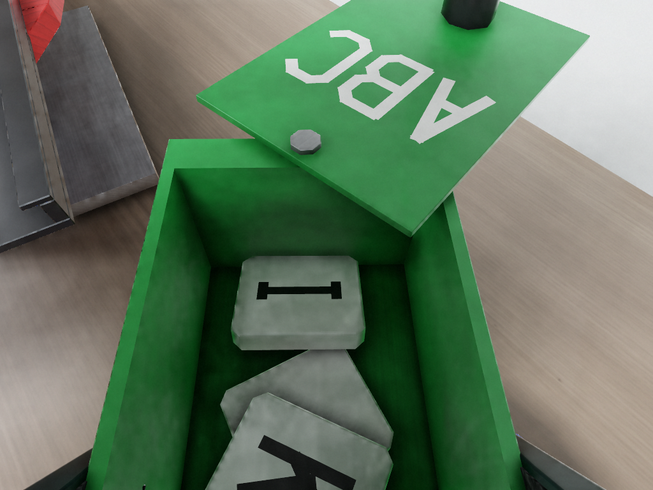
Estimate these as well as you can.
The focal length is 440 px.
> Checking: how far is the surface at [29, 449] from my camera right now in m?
0.200 m.
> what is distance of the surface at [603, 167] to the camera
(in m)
0.278 m.
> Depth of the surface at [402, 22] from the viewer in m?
0.133 m.
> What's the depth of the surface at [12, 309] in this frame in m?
0.240 m.
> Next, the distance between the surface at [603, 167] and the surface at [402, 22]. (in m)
0.211 m.
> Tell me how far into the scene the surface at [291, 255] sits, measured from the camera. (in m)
0.132 m.
